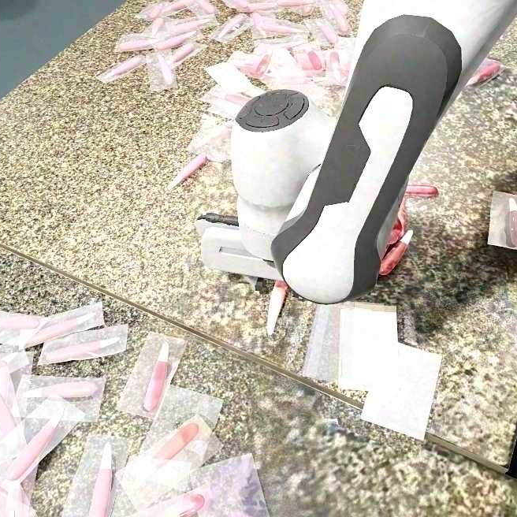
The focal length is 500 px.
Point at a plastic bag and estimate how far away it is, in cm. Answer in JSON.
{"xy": [371, 351], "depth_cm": 64.5}
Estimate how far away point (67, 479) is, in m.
0.59
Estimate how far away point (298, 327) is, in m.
0.69
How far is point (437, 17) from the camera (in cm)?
28.4
